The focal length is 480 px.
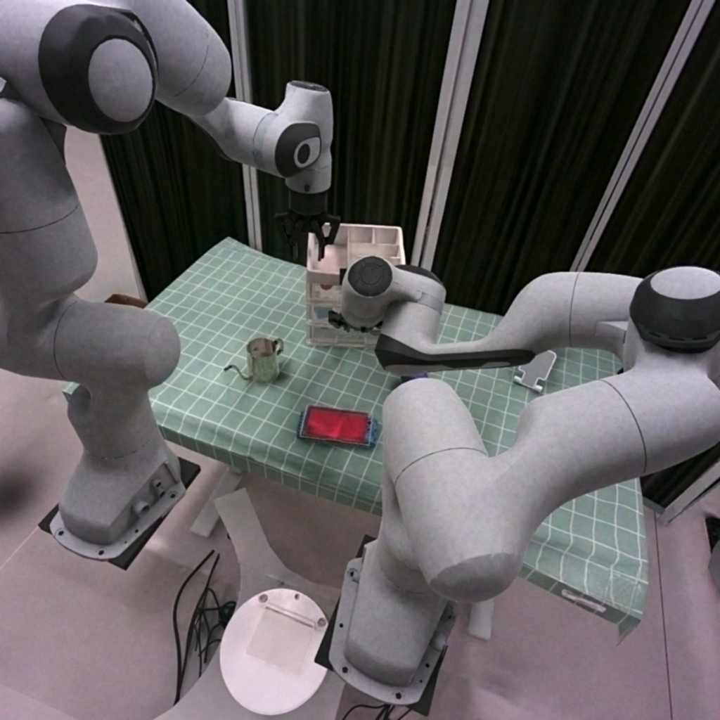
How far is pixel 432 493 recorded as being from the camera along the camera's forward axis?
1.547ft

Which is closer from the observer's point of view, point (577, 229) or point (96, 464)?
point (96, 464)

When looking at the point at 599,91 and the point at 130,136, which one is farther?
the point at 130,136

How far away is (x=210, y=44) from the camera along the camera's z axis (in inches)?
22.10

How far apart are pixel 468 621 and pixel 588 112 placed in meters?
1.413

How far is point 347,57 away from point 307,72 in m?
0.104

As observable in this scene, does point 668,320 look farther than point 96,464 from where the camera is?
No

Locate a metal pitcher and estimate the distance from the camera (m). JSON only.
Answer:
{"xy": [259, 368], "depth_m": 1.036}

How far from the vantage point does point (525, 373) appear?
1.124 m

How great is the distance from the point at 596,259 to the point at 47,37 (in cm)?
135.1

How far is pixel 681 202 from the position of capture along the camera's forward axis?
1180mm

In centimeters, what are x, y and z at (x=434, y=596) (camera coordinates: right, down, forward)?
(10.0, 31.8, 64.7)

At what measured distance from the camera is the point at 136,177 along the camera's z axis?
1.574 m

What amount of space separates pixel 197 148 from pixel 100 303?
0.926m

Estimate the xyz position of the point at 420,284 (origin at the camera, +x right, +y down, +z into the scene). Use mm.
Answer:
(100, -124, 792)

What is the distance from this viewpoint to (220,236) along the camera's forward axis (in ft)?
5.072

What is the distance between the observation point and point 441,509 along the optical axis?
1.502 ft

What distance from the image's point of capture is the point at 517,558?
1.460 feet
